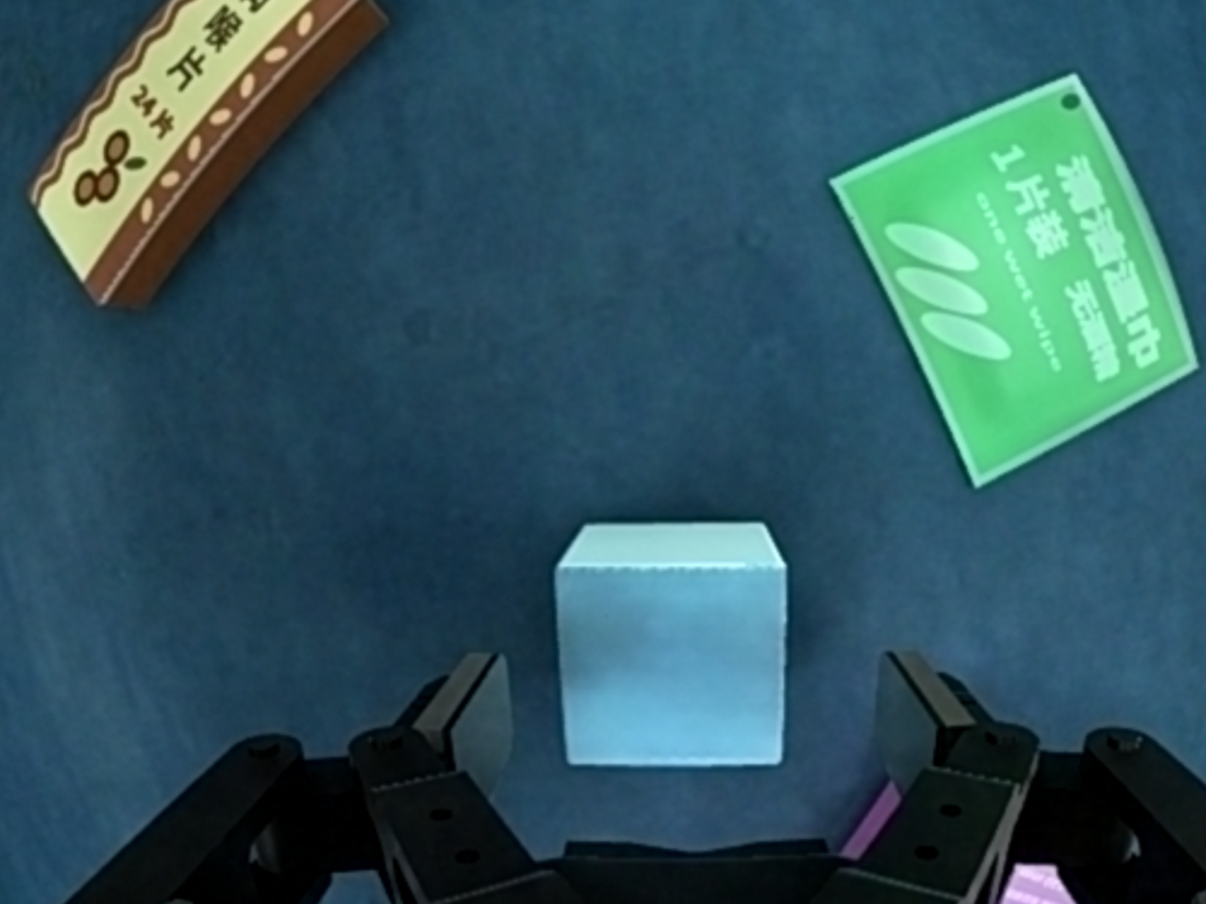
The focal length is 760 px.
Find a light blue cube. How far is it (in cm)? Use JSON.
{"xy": [683, 652], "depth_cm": 16.4}
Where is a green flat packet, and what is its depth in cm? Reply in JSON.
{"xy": [1050, 280], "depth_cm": 19.6}
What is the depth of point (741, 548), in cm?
17.7
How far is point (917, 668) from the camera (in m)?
0.13
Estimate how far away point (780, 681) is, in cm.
16.5
